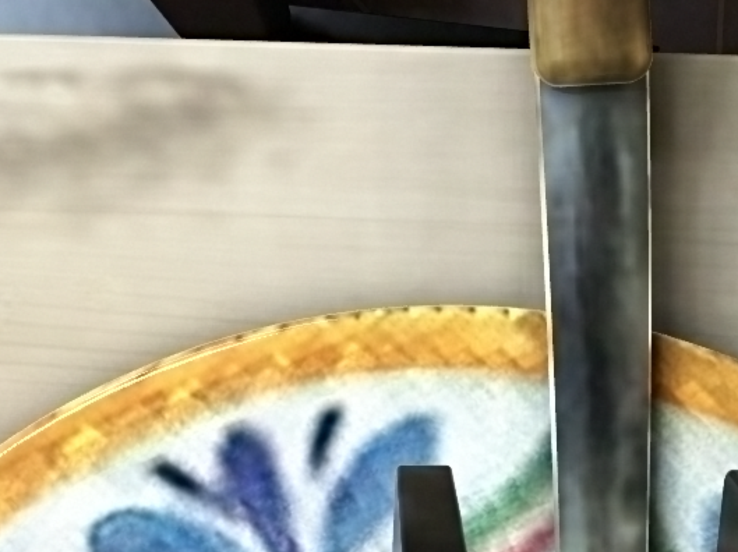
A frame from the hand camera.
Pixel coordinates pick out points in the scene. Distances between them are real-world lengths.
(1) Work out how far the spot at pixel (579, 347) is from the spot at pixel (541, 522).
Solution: about 3.4 centimeters
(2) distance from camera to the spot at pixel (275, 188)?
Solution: about 23.8 centimeters
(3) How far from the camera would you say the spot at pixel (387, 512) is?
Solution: about 22.5 centimeters
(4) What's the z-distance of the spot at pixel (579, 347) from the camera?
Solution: about 21.2 centimeters
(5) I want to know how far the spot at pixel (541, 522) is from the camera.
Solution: about 22.5 centimeters
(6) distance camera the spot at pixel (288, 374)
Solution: about 22.1 centimeters
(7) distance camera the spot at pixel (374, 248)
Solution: about 23.8 centimeters
